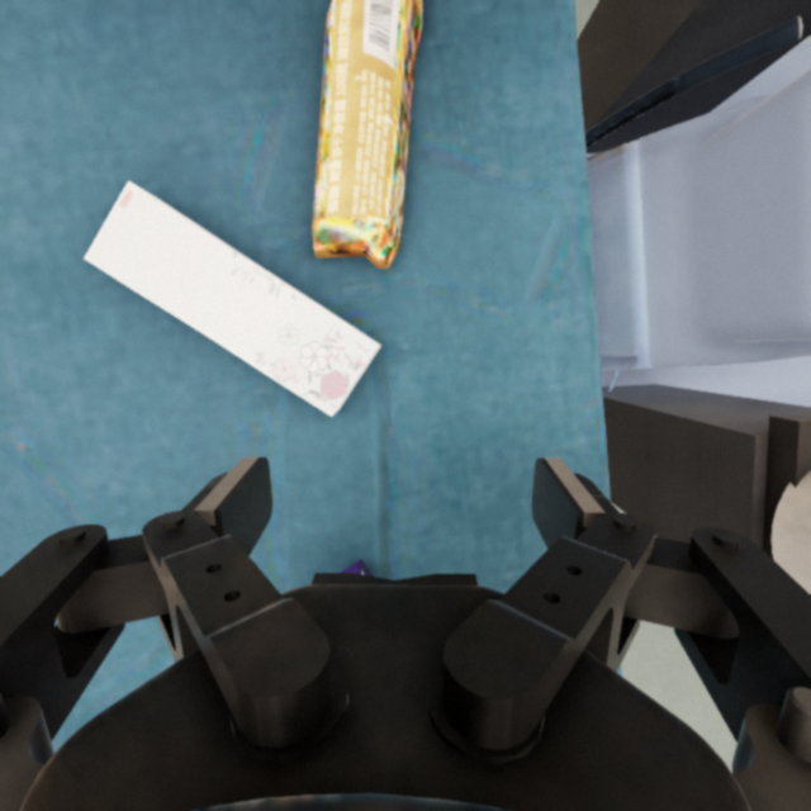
<question>Fingertips: closer than 30 centimetres to the white box at [281, 323]? Reply YES or NO.</question>
<answer>YES.</answer>
<question>Question for the scene: gripper goes 10 centimetres ahead in its facing direction — is the golden biscuit packet at [354, 137] still beyond it? Reply YES or NO.</question>
<answer>YES.</answer>
<question>fingertips to the surface at [393, 118], forward component along the approach axis only? Round it. Say it as you would aloud.</question>
<answer>Nineteen centimetres.</answer>
